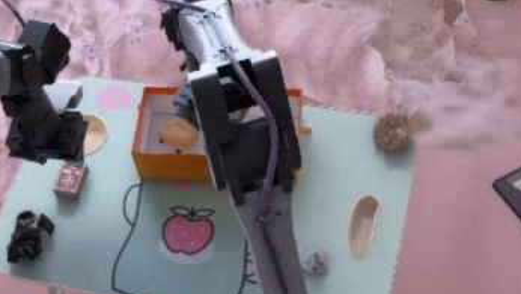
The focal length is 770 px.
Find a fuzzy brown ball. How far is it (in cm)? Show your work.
Position in the image: (396, 134)
Endpoints: (377, 117), (404, 145)
Span in pixels = √((404 - 377)² + (145 - 117)²) = 39 px
Real span ≈ 5.9 cm
Distance from the camera = focal length × real span / span in pixels = 770 × 5.9 / 39 = 116.5 cm
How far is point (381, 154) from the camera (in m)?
1.169
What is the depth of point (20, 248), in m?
1.153
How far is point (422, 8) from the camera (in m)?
1.473
